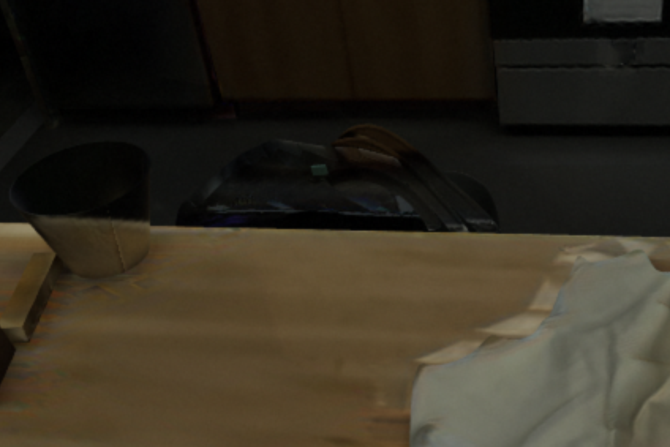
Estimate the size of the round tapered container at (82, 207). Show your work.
Actual size ≈ 16.3 cm
Edges: (79, 143), (79, 276)
Apparent size = 276 − 143 = 133 px
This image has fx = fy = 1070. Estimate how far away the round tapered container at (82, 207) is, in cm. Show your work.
Distance from the camera = focal length × actual size / apparent size = 1070 × 16.3 / 133 = 131.1 cm
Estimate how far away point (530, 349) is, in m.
0.988
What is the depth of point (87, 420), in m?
1.057
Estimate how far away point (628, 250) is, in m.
1.159
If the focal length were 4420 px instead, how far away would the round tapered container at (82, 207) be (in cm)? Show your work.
Distance from the camera = focal length × actual size / apparent size = 4420 × 16.3 / 133 = 541.7 cm
